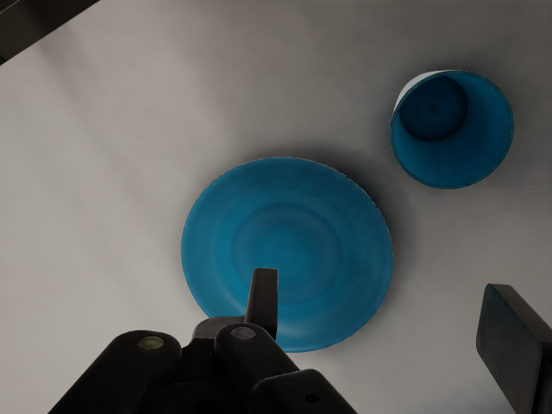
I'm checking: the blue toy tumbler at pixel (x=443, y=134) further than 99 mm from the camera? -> Yes
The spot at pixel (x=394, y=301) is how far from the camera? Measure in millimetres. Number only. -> 278
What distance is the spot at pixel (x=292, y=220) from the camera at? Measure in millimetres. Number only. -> 267
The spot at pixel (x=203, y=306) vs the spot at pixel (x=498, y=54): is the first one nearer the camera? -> No
